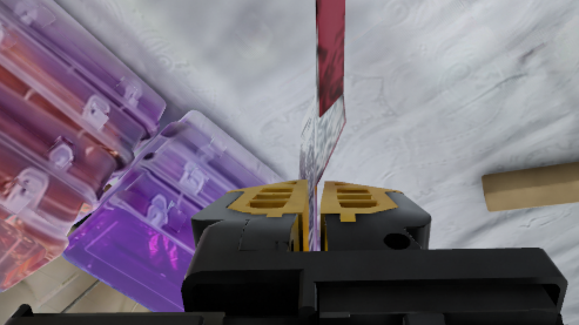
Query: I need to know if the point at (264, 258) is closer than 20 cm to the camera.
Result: yes
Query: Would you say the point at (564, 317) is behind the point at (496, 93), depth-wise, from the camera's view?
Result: yes
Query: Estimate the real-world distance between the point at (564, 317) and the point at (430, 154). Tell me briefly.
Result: About 28.1 cm, straight-line.
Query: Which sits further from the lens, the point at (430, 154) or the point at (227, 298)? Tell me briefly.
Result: Probably the point at (430, 154).
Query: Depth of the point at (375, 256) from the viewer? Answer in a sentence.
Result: It's 8.3 cm away.
